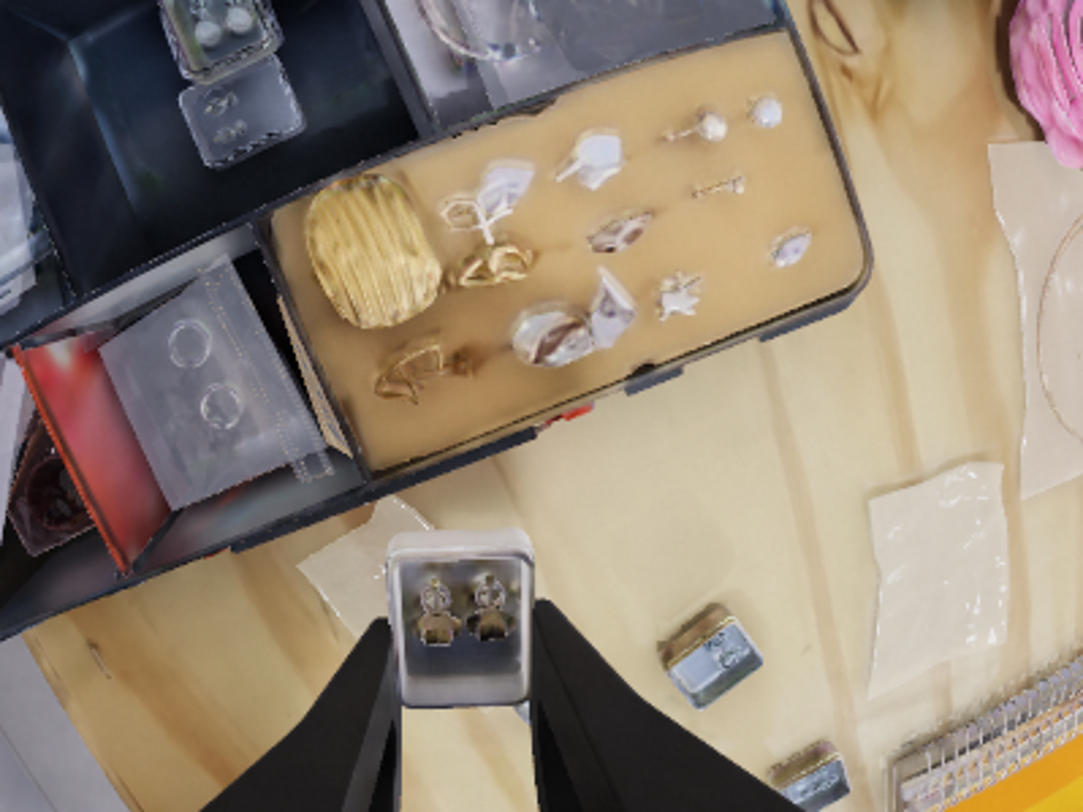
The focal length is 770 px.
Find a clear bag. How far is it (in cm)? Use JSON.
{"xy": [1078, 408], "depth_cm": 18.9}
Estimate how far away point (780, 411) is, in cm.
19.2
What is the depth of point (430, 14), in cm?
14.5
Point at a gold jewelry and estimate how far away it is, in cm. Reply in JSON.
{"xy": [397, 259], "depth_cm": 12.8}
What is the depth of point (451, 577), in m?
0.11
